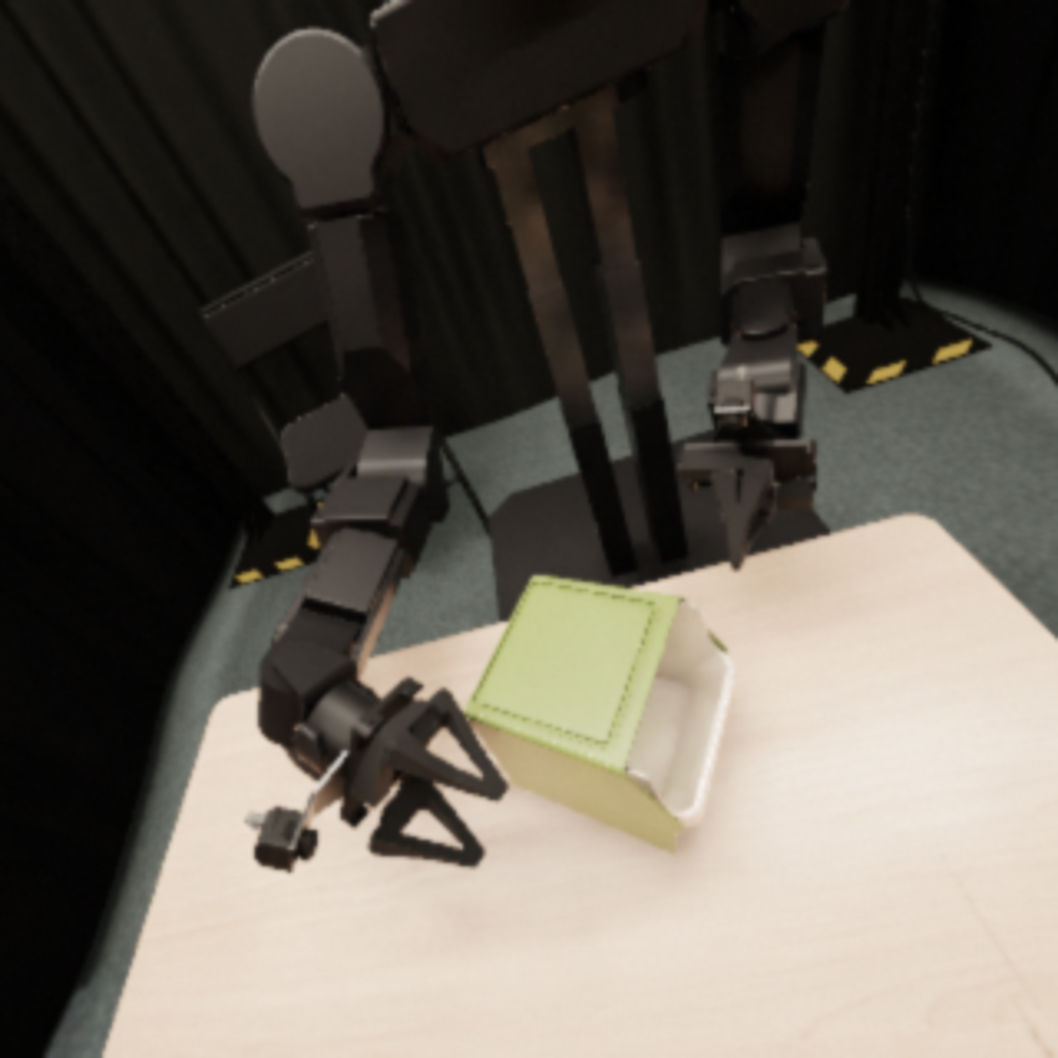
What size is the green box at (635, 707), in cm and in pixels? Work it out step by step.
Physical size ≈ 17.2 cm
Endpoints: (496, 646), (720, 744)
Size in the image = √((720 - 496)² + (744 - 646)²) = 244 px
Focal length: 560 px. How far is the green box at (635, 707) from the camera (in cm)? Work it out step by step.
Distance from the camera = focal length × physical size / size in the image = 560 × 17.2 / 244 = 39.5 cm
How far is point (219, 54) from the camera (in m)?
1.407
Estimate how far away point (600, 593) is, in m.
0.449
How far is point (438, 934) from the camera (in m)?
0.436
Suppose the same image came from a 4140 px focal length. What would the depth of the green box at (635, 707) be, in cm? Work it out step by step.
Distance from the camera = focal length × physical size / size in the image = 4140 × 17.2 / 244 = 291.8 cm
